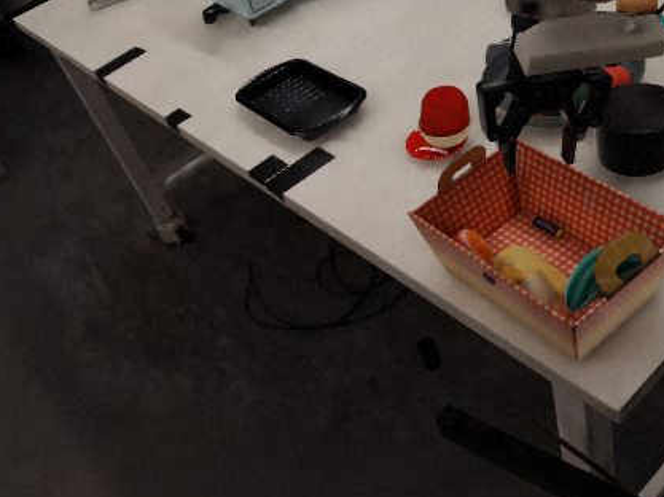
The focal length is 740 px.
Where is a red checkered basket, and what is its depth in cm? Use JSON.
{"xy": [448, 212], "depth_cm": 91.1}
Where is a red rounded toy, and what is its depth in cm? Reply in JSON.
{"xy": [443, 115], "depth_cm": 106.2}
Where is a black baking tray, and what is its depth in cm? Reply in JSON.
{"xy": [300, 91], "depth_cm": 132.7}
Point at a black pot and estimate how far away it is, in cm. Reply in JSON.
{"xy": [631, 115], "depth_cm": 103.9}
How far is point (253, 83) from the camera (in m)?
1.332
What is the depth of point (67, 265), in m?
2.338
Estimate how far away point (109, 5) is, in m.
1.807
